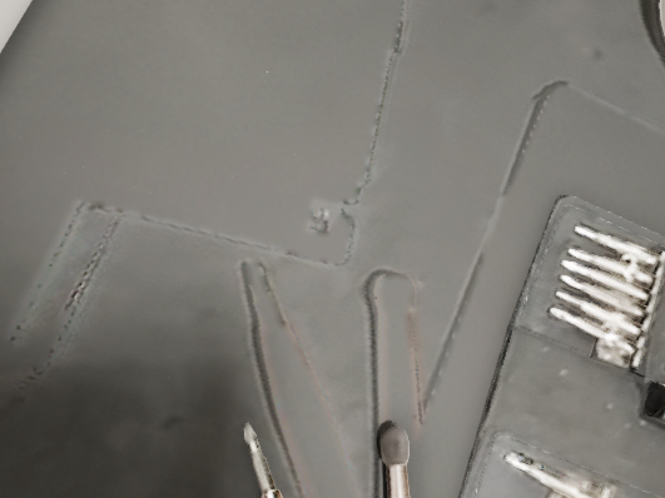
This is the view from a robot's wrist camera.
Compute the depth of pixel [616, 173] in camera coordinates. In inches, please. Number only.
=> 10.4
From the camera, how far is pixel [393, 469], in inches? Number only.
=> 8.6
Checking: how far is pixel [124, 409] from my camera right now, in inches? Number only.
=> 8.4
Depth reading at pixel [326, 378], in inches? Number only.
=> 8.9
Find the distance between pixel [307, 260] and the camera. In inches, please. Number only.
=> 9.2
